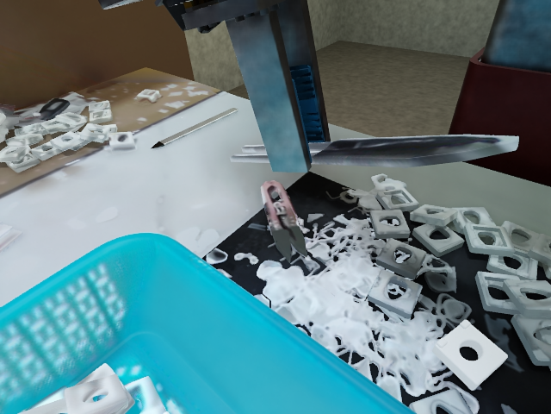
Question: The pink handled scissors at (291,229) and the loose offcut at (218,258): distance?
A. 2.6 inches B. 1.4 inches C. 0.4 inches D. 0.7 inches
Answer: A.

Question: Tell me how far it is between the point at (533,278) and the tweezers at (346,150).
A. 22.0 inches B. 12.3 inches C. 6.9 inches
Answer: C.

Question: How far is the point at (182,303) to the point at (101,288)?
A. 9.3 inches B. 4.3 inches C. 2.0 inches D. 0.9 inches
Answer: C.

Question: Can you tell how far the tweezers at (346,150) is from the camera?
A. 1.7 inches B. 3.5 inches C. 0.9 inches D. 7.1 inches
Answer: D.

